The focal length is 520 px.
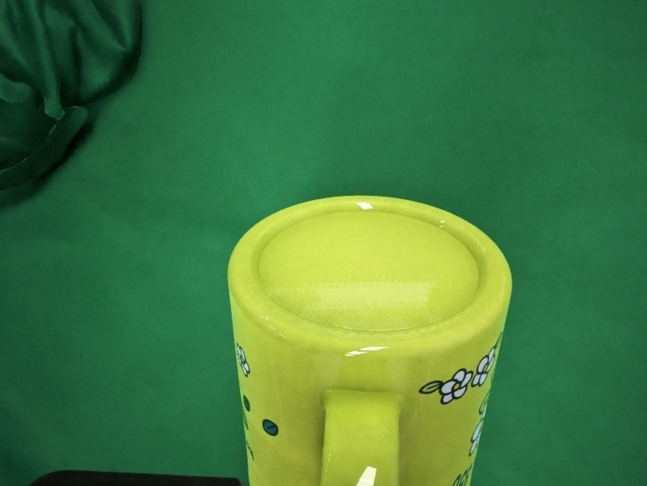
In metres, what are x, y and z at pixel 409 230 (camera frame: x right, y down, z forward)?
(0.029, -0.004, 0.174)

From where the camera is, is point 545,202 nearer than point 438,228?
No

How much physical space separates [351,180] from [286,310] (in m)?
0.14

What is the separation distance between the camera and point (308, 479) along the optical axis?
0.15 metres

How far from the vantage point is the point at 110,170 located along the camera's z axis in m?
0.28

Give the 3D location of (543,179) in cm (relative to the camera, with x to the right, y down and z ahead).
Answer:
(10.8, -3.1, 25.6)

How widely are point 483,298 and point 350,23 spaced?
0.644 feet

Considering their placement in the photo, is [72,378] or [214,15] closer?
[72,378]

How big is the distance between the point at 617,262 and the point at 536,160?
0.06m

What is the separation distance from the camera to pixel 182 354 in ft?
0.83

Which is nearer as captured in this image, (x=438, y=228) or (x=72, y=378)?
(x=438, y=228)

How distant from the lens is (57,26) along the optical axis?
260mm

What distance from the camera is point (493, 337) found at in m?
0.14

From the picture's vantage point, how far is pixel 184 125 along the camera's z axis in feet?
0.91

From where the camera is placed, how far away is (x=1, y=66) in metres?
0.23

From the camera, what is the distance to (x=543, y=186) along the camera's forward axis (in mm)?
255

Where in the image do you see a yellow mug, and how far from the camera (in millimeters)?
[407,357], 122 millimeters

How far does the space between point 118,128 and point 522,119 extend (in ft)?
0.69
